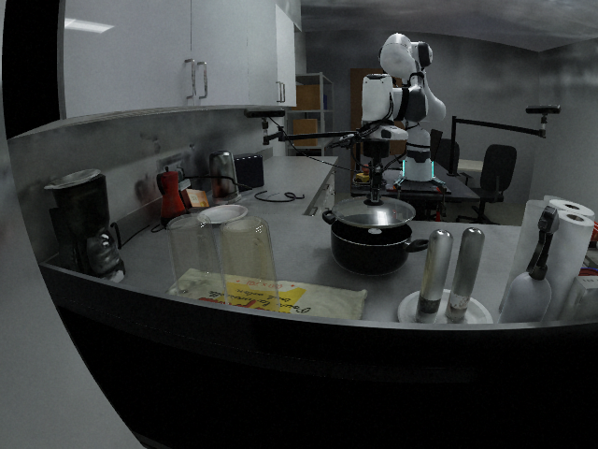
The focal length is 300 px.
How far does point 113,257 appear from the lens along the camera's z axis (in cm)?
78.5

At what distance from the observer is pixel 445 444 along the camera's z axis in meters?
0.591

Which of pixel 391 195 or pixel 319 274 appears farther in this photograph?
pixel 391 195

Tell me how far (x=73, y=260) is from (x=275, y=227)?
0.741 m

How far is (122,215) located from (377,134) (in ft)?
3.294

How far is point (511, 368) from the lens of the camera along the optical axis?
0.449 m

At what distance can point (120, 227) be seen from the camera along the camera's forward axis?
1.043m

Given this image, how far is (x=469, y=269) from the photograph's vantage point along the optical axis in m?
0.547

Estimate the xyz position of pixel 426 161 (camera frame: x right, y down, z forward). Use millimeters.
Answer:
(599, -296, 1299)

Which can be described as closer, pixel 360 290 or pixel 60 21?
pixel 60 21

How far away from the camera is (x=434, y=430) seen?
22.53 inches

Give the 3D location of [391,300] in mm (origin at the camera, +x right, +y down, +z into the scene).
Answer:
(229, 188, 699)

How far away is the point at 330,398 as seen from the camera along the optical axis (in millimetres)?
584

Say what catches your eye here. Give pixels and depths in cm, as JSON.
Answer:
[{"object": "coffee maker carafe", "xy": [107, 256], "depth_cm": 76.7}, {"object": "glass pot lid", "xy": [391, 214], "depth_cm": 77.4}]

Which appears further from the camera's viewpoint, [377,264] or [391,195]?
[391,195]

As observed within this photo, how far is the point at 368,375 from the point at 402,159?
5.796 feet

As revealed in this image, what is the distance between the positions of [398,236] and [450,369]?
0.516 m

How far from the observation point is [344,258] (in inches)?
32.06
